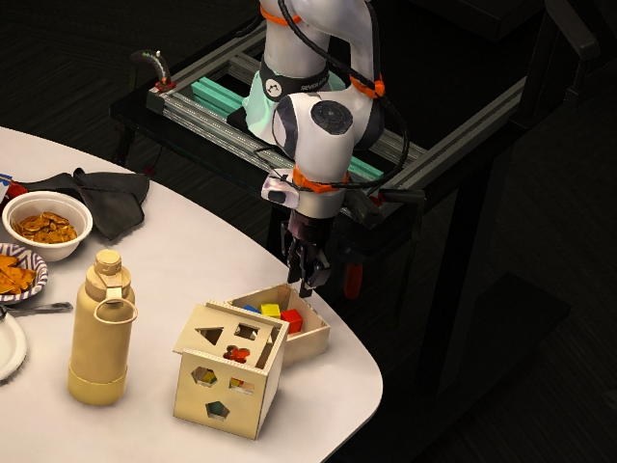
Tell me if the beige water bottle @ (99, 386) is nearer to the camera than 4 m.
Yes

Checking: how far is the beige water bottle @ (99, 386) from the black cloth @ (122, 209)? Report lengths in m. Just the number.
0.48

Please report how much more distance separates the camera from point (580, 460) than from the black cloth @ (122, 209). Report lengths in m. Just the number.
0.84

